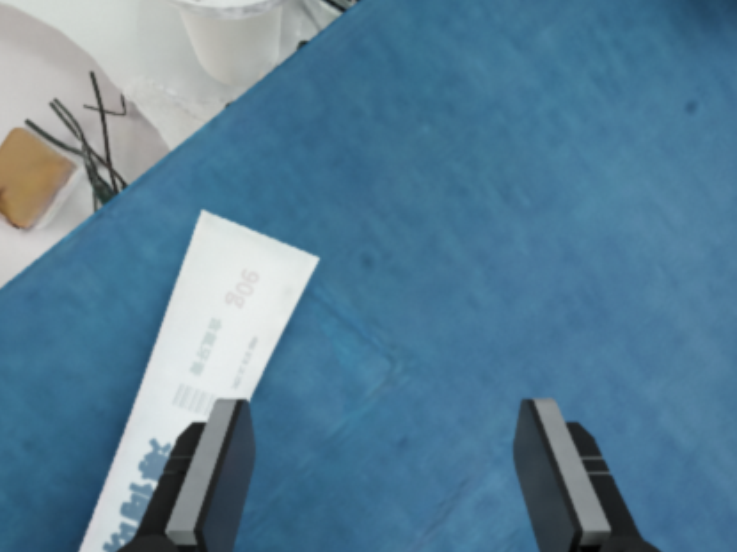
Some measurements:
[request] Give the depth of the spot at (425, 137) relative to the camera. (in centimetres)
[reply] 24.5 cm
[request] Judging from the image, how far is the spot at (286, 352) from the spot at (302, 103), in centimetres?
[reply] 10.8 cm
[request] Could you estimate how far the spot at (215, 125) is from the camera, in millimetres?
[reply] 228 mm
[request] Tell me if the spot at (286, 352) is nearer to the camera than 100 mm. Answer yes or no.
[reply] no
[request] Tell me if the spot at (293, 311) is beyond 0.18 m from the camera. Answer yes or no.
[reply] yes
